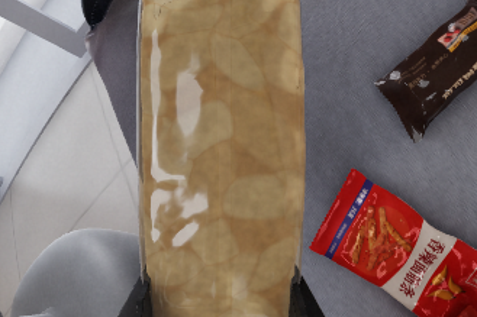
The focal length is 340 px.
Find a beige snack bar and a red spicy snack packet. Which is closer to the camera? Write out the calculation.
Beige snack bar: pixel (232, 175), depth ≈ 7.1 cm
Red spicy snack packet: pixel (416, 280), depth ≈ 17.0 cm
Compare the depths: 7.1 < 17.0
Closer to the camera: beige snack bar
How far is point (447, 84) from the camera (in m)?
0.178
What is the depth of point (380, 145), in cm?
21.3
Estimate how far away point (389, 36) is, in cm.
22.6
